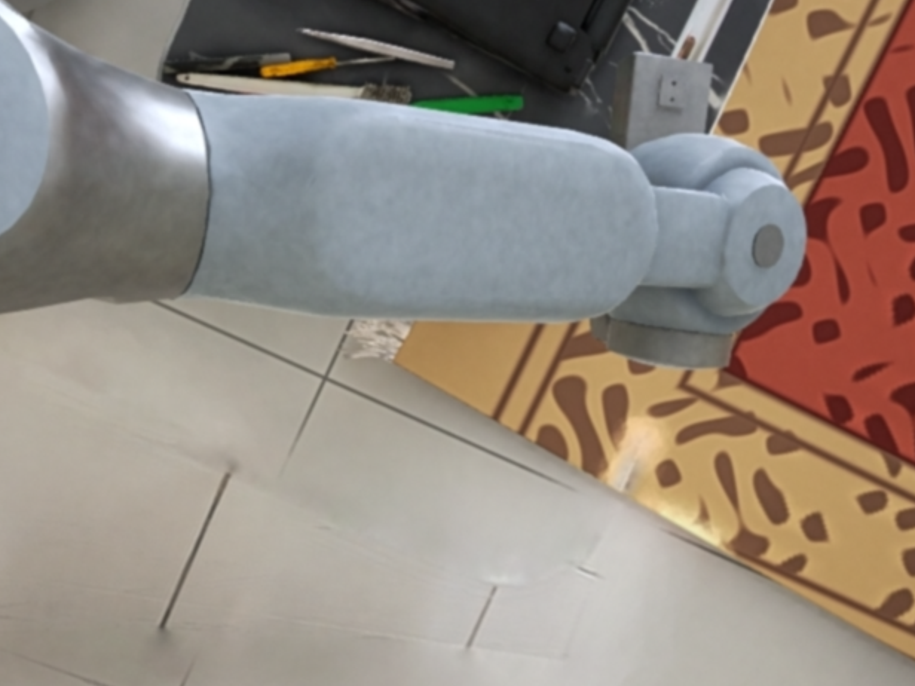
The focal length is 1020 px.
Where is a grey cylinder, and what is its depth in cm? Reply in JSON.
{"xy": [257, 60], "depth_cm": 73.9}
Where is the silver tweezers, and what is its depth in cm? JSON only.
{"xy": [416, 58], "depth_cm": 76.0}
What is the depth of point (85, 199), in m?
0.279
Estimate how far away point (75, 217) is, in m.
0.277
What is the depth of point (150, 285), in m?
0.323
